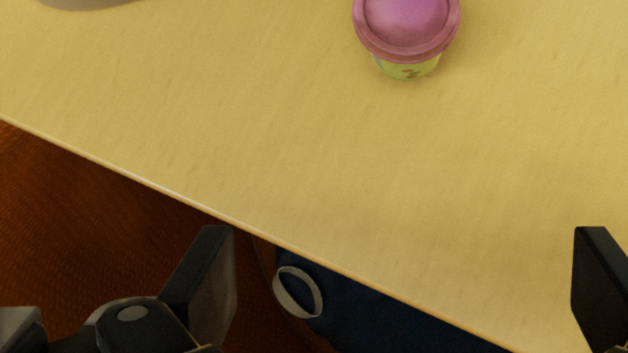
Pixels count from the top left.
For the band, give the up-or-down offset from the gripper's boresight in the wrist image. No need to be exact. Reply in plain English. 22 centimeters down.
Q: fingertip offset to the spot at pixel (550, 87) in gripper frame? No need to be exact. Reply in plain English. That's 8 centimeters right, 0 centimeters up and 18 centimeters forward.
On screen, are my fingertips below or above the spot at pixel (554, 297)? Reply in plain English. The fingertips appear above the spot at pixel (554, 297) in the frame.
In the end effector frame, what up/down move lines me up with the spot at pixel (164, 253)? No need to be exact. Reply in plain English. Move 17 centimeters down.
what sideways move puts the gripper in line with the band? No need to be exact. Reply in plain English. Around 9 centimeters left.
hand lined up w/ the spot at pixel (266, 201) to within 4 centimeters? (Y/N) N
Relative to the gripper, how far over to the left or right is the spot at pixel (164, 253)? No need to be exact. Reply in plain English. For the spot at pixel (164, 253): 18 centimeters left.
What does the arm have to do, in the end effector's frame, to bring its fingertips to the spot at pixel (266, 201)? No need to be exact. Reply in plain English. The hand-frame displacement from the fingertips to the spot at pixel (266, 201) is 6 centimeters left, 5 centimeters down and 15 centimeters forward.
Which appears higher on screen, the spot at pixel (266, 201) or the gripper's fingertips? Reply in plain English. In the camera image, the spot at pixel (266, 201) appears higher than the gripper's fingertips.
